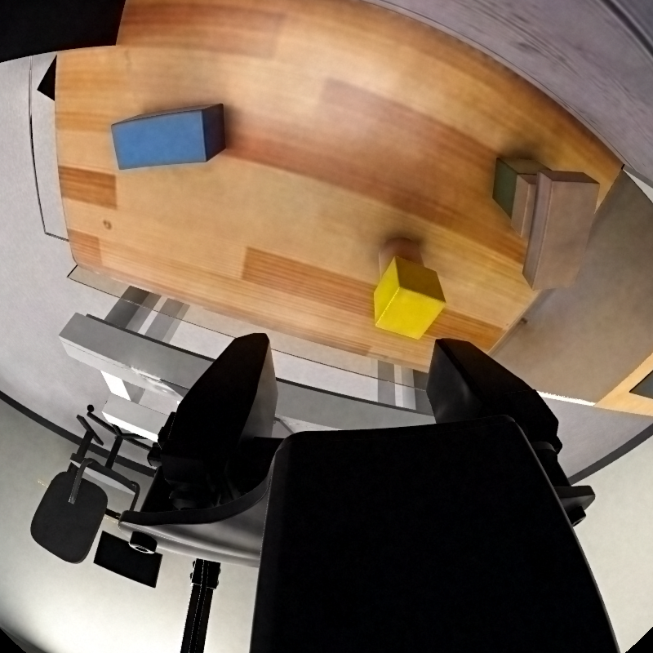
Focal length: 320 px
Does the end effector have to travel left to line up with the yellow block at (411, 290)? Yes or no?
no
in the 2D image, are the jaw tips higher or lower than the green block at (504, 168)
lower
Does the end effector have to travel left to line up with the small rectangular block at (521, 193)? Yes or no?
no
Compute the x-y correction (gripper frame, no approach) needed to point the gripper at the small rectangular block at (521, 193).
3.4 inches right / 2.2 inches up
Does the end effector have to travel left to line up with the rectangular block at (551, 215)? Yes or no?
no
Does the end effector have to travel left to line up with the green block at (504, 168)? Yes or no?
no
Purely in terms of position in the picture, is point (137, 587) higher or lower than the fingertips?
lower
